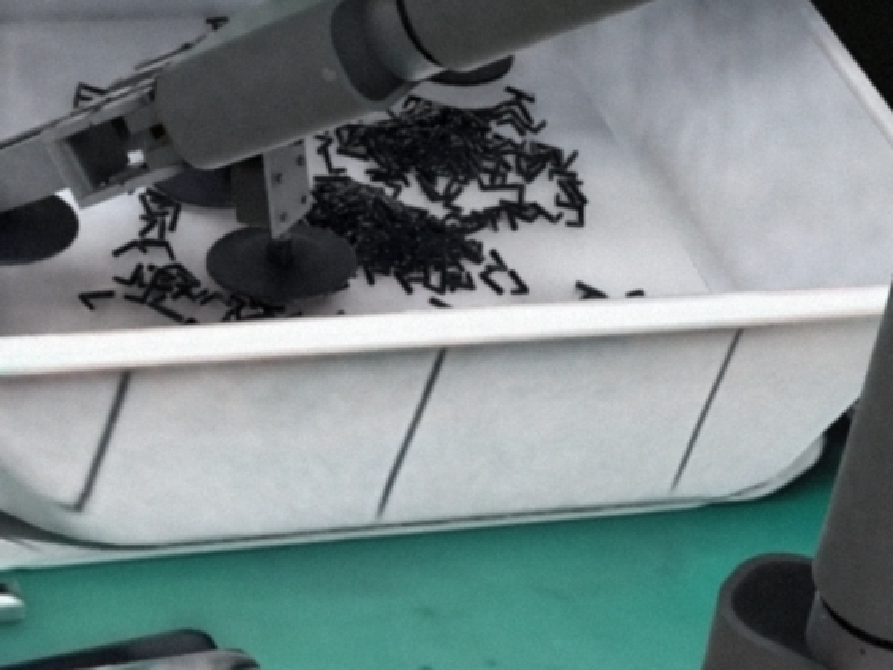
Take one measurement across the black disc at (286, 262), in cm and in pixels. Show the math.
Physical size: about 6.3 cm
Opposite edges: (205, 262), (356, 262)
Size in the image = 356 - 205 = 151 px
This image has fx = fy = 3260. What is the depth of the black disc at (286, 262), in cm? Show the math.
Depth = focal length * physical size / size in the image = 3260 * 6.3 / 151 = 136.0 cm
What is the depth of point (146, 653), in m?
1.175
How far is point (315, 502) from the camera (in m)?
1.241
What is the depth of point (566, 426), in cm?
125.2
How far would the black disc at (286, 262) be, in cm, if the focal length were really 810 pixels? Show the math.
Depth = focal length * physical size / size in the image = 810 * 6.3 / 151 = 33.8 cm
